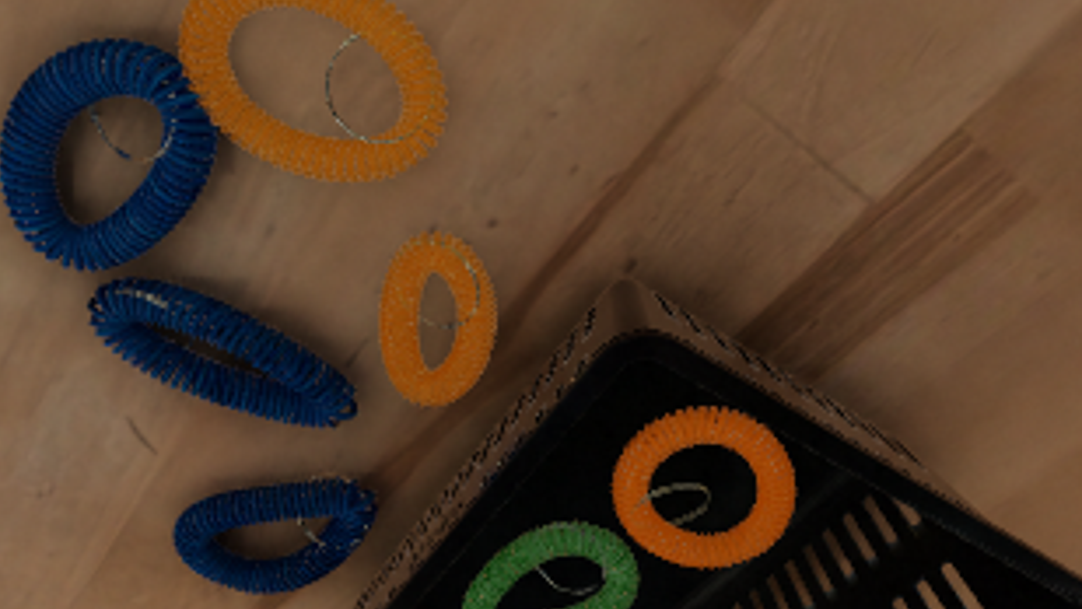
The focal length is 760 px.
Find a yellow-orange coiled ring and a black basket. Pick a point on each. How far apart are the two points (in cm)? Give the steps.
Yellow-orange coiled ring: at (204, 61), depth ≈ 14.5 cm
Black basket: at (502, 491), depth ≈ 13.4 cm
Gap across the image ≈ 9.7 cm
Depth gap = 14.5 - 13.4 = 1.1 cm
Distance = sqrt(gap across the image^2 + depth gap^2) = sqrt(9.7^2 + 1.1^2) = 9.8 cm
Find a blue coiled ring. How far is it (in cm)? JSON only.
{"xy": [124, 64], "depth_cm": 14.5}
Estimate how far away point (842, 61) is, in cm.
14.9
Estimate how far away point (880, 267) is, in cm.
17.1
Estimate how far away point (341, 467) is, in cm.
20.8
